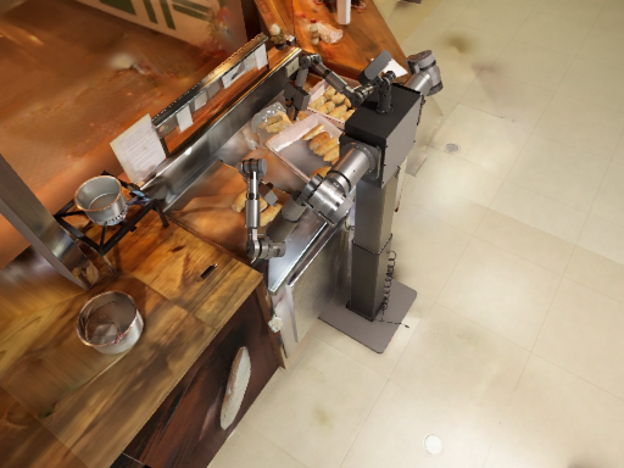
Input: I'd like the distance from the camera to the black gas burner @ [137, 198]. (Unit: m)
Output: About 1.89 meters.
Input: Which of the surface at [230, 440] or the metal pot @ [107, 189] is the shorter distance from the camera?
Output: The metal pot @ [107, 189].
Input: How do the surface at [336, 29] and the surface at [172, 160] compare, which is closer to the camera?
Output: The surface at [172, 160].
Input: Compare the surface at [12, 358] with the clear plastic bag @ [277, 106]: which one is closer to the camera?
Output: The surface at [12, 358].
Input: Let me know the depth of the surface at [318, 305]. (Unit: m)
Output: About 2.57 meters.
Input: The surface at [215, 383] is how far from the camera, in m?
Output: About 2.02 meters.
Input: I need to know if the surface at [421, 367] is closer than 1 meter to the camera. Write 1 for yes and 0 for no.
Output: 0
